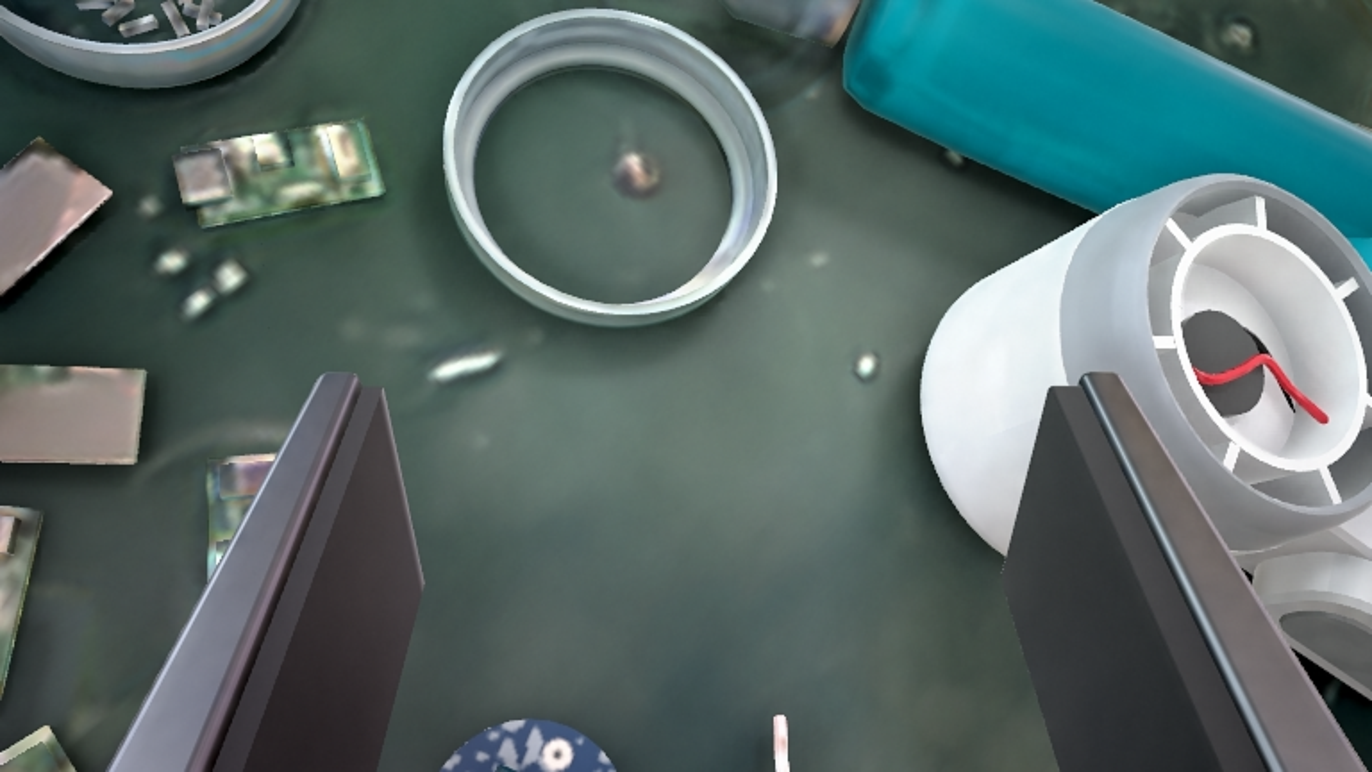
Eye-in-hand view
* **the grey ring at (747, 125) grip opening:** 0.059 metres
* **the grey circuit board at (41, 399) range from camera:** 0.166 metres
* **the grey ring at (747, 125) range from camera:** 0.204 metres
